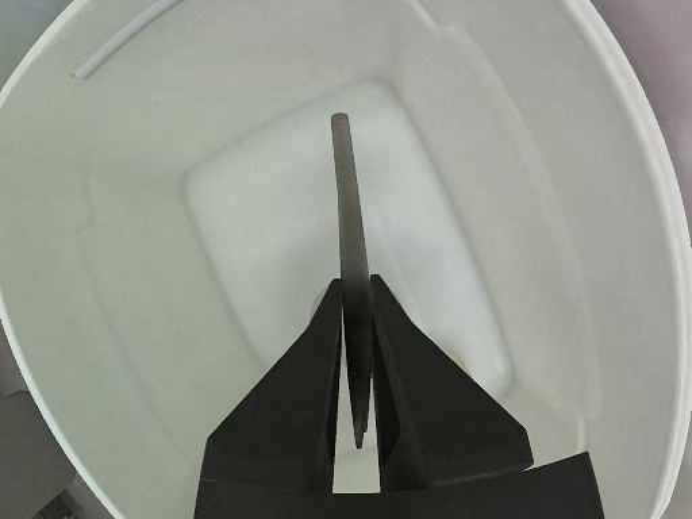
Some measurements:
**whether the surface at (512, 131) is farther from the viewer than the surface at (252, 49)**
no

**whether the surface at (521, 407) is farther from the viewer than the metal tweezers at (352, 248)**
yes

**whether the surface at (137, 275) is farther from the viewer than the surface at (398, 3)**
yes

